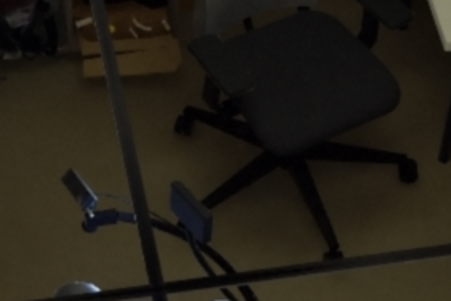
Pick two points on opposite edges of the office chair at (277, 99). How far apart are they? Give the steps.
Actual size ≈ 57.3 cm
Opposite edges: (206, 102), (401, 96)
Apparent size = sqrt((401 - 206)^2 + (102 - 96)^2) = 195 px
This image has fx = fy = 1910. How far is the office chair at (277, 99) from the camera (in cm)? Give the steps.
Depth = focal length * actual size / apparent size = 1910 * 57.3 / 195 = 561.2 cm
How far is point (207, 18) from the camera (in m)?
5.493
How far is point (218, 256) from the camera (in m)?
4.325
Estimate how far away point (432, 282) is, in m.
5.828
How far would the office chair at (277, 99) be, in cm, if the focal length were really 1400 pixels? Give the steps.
Depth = focal length * actual size / apparent size = 1400 * 57.3 / 195 = 411.4 cm
